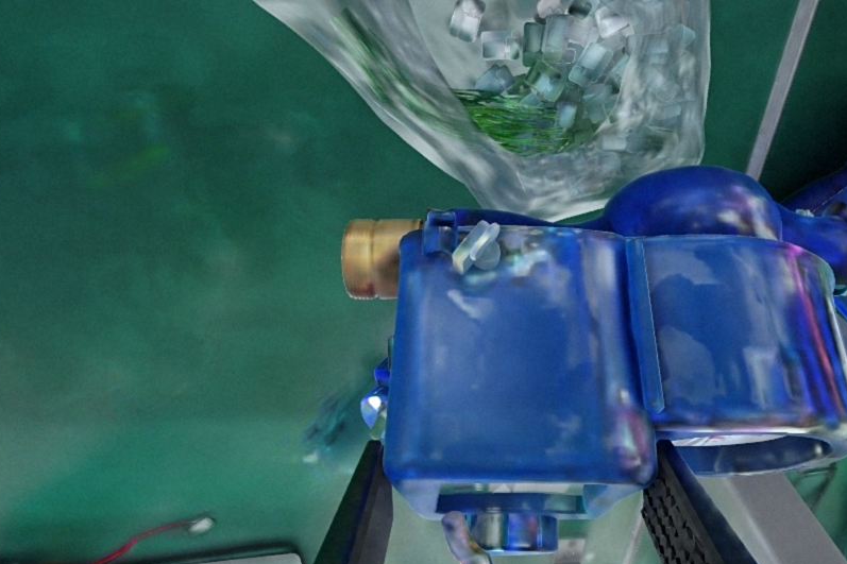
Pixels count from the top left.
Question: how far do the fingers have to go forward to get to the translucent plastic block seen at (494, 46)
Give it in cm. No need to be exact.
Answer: about 23 centimetres

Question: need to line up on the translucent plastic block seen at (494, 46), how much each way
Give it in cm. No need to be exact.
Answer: left: 0 centimetres and up: 14 centimetres

